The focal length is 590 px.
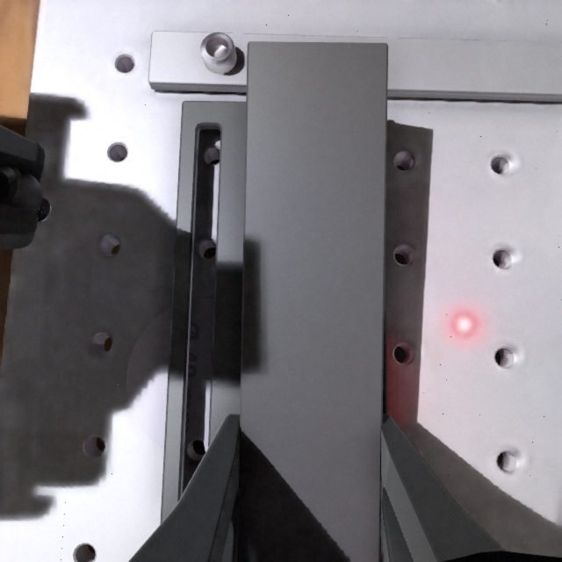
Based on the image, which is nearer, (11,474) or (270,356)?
(270,356)

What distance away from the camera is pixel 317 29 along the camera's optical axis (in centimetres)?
16.2

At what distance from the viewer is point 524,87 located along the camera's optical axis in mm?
154

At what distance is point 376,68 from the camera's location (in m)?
0.123

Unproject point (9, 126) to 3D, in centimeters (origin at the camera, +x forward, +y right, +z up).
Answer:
(17.4, -8.0, 4.5)

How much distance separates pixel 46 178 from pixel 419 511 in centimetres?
12.1

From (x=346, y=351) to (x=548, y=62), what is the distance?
9.7cm

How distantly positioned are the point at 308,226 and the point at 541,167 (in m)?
0.073

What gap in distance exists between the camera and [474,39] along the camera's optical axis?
16.1 cm

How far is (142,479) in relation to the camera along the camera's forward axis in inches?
5.66

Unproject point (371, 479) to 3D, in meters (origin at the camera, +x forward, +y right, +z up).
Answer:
(0.121, 0.018, -0.040)

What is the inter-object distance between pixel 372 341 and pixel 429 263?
0.129 ft

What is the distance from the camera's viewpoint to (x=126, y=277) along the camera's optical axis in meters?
0.152

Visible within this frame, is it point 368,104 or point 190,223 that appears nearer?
point 368,104

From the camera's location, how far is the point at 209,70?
155mm

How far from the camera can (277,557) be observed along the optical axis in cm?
12.1
